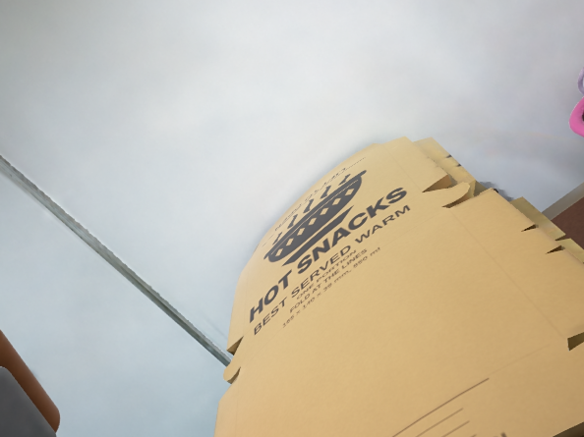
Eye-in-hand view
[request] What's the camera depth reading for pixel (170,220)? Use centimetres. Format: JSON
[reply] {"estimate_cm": 56.0}
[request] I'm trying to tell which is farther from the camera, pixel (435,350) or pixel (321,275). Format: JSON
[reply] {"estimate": "pixel (321,275)"}
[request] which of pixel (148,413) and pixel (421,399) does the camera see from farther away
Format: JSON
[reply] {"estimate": "pixel (148,413)"}
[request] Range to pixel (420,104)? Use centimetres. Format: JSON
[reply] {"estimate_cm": 53.4}
